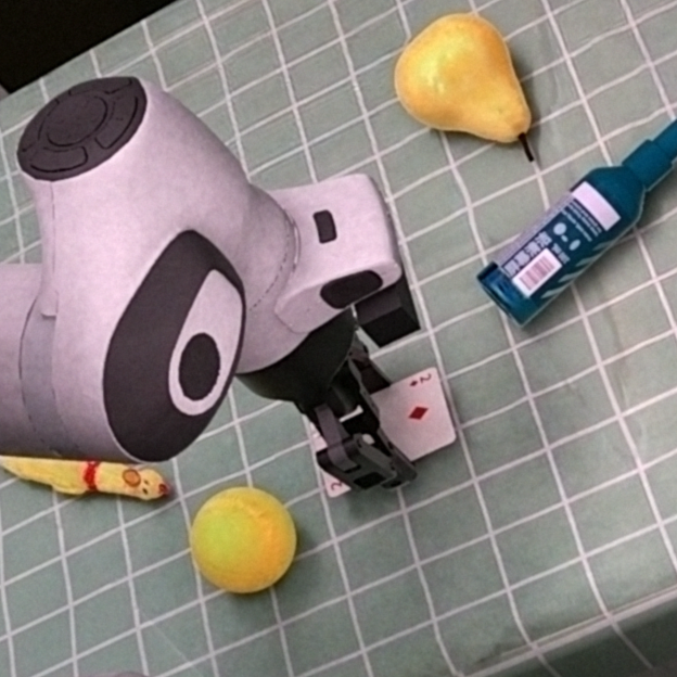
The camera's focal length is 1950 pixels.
**Estimate the true distance between the spot at pixel <3, 93> and the blue bottle seen at <535, 262>.**
0.78 m

**how far between the yellow pear seen at <467, 82> and the yellow ball seen at <259, 537>**
0.32 m

**How far away from the viewer does the yellow ball seen at <259, 537> sit?**
1.14 m

